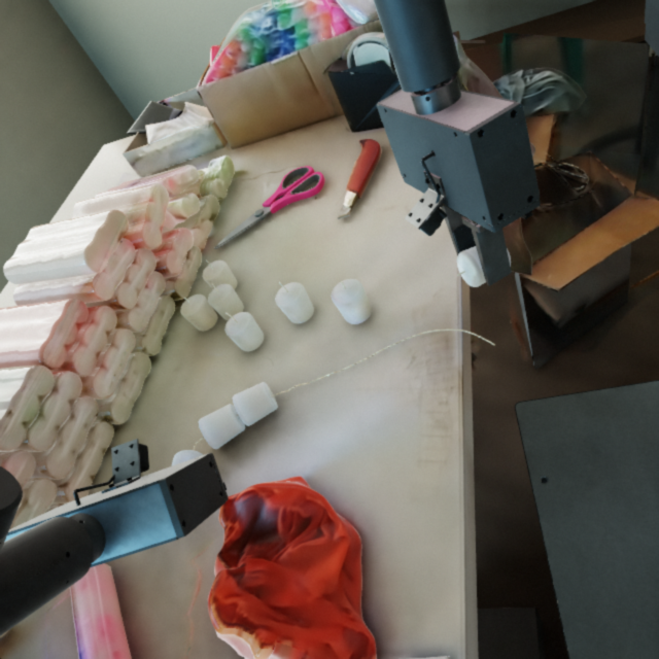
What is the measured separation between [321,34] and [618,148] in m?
0.866

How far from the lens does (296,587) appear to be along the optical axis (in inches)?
15.99

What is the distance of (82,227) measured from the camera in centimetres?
68.0

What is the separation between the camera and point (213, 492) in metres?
0.427

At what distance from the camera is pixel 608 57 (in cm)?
138.7

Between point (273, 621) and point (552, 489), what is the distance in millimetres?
577

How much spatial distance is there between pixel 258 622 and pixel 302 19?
2.767 feet

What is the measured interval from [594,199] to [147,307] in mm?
1122

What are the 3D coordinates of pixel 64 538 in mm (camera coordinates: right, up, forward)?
(-174, -137, 339)

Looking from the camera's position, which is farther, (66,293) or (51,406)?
(66,293)

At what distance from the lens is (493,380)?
1335 mm

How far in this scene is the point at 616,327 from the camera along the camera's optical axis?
4.255ft

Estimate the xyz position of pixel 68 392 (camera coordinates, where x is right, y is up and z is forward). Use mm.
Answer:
(-307, -75, 609)

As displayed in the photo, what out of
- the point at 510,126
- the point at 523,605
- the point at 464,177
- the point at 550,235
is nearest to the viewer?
the point at 510,126

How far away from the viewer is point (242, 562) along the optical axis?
0.423 m

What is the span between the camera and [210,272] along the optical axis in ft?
2.361

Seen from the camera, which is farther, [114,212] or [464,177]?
[114,212]
